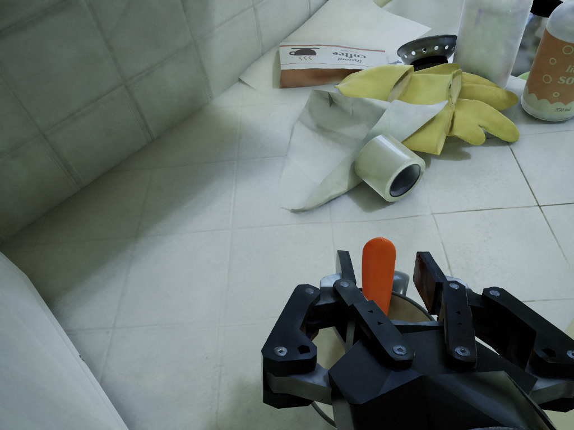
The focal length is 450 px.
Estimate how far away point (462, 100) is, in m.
0.525
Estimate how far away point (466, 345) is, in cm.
18.5
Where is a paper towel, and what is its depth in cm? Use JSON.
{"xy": [320, 149], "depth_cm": 55.3}
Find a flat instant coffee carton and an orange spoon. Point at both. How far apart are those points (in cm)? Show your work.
Flat instant coffee carton: at (302, 51), depth ≈ 64.9 cm
Orange spoon: at (376, 286), depth ≈ 30.7 cm
Difference in the image plane ≈ 28.9 cm
Depth difference = 64.9 - 30.7 = 34.2 cm
Straight-line distance = sqrt(difference in the image plane^2 + depth difference^2) = sqrt(28.9^2 + 34.2^2) = 44.8 cm
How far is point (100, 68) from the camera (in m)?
0.500
